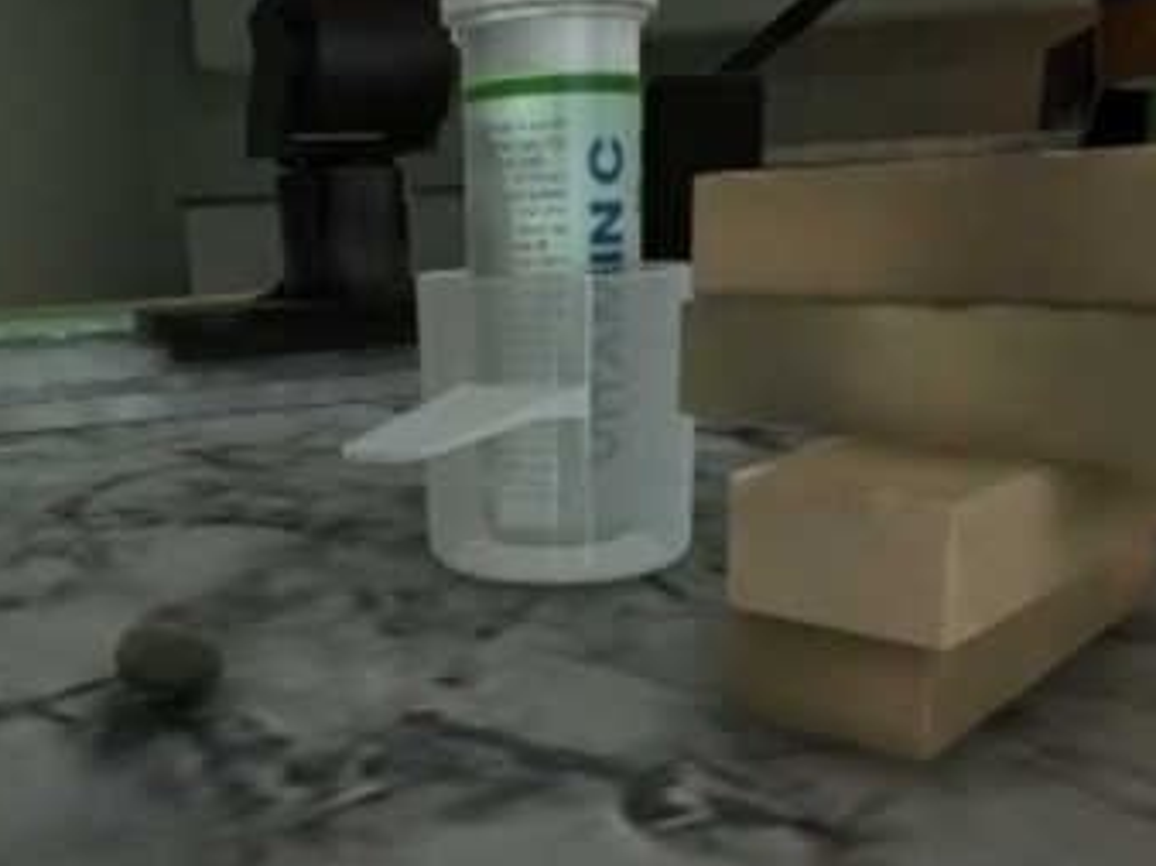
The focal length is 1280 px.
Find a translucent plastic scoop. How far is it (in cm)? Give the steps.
Position in the image: (538, 439)
Edge pixels: (518, 278), (518, 581)
Size in pixels = 581 - 278 = 303 px
Real size ~ 4.6 cm
Distance = focal length * real size / size in pixels = 1280 * 4.6 / 303 = 19.4 cm
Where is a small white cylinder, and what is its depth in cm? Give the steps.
Position in the image: (548, 145)
Edge pixels: (465, 147), (638, 147)
Size in pixels = 638 - 465 = 173 px
Real size ~ 2.7 cm
Distance = focal length * real size / size in pixels = 1280 * 2.7 / 173 = 20.0 cm
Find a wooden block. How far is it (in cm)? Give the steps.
Position in the image: (1058, 224)
Edge pixels: (1089, 150), (1089, 307)
Size in pixels = 307 - 150 = 157 px
Real size ~ 1.5 cm
Distance = focal length * real size / size in pixels = 1280 * 1.5 / 157 = 12.2 cm
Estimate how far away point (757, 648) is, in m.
0.146
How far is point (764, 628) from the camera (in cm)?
14.4
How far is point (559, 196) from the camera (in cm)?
19.7
